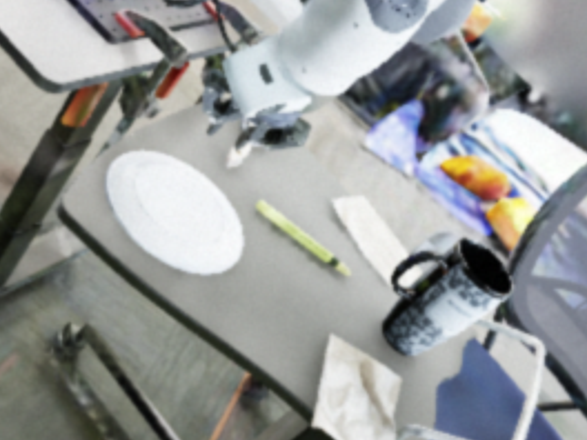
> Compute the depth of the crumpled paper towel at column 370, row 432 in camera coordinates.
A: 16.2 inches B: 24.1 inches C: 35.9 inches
C
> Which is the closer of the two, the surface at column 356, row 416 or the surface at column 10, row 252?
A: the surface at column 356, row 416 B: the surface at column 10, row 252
A
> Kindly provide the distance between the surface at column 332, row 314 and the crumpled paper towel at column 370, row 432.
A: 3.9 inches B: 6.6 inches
B
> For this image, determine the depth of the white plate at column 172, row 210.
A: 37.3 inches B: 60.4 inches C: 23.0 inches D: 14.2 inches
A
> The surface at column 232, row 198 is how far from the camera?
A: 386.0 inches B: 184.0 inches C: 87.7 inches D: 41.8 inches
D
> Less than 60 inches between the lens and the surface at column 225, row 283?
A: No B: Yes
B
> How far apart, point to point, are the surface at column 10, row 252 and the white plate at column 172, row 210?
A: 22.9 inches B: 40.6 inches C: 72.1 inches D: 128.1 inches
A
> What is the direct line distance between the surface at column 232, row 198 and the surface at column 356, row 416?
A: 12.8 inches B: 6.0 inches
A
